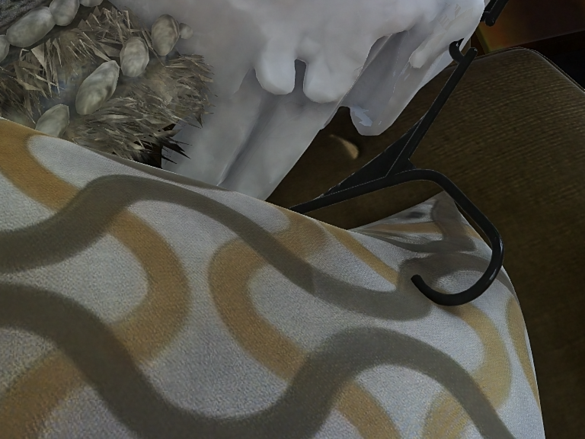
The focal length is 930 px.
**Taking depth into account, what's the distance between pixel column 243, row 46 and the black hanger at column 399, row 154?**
Measured point to point, pixel column 243, row 46 and the black hanger at column 399, row 154 are 12.6 cm apart.

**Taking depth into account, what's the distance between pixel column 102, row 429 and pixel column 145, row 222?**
Measured point to point, pixel column 102, row 429 and pixel column 145, row 222 are 10.8 cm apart.

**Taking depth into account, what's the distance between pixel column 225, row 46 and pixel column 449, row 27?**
Measured point to point, pixel column 225, row 46 and pixel column 449, row 27 are 14.9 cm apart.

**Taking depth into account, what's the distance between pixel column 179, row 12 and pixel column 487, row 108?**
Measured point to point, pixel column 179, row 12 and pixel column 487, row 108 are 26.1 cm apart.

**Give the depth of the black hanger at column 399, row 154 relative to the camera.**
The range from the camera to the black hanger at column 399, row 154 is 58.8 cm.

